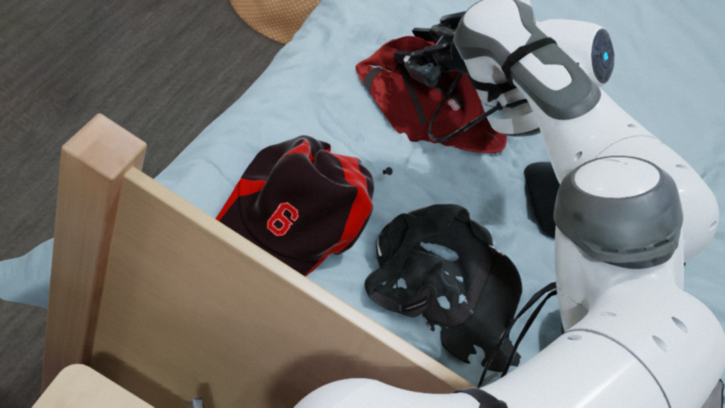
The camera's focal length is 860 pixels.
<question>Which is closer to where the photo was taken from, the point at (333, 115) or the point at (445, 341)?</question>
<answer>point at (445, 341)</answer>
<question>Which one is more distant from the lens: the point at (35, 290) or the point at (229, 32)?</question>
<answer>point at (229, 32)</answer>
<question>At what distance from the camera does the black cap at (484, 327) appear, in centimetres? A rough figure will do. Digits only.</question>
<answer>116</answer>
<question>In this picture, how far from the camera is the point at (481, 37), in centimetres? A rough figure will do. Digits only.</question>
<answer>101</answer>
